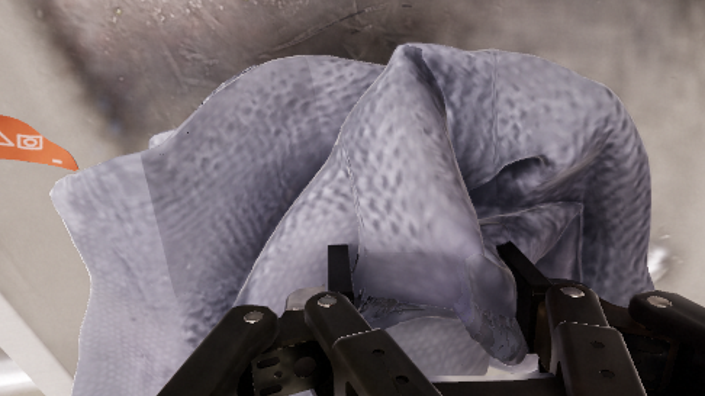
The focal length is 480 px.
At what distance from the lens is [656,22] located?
10.53 inches

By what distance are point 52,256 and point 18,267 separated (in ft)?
0.073

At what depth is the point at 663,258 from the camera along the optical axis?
33.8 cm

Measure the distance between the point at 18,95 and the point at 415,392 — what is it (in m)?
0.242

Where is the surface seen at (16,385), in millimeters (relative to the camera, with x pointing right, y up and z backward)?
(-282, -157, -387)

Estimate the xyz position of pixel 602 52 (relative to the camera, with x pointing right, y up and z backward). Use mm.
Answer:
(140, 82, -279)

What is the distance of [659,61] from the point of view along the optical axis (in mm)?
278

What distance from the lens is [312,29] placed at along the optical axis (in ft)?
0.874

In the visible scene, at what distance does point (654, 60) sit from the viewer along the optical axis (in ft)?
0.913

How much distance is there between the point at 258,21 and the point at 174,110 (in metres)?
0.075

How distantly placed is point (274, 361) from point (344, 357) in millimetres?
26

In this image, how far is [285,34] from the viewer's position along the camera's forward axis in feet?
0.875

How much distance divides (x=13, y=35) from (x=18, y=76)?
20 millimetres

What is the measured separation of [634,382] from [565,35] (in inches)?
9.25

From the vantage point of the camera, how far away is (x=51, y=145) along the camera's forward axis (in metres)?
0.151

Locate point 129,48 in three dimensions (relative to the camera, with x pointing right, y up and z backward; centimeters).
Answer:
(-12.5, 8.3, -26.2)

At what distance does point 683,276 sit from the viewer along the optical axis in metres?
0.326

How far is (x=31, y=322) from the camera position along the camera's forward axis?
0.211 meters
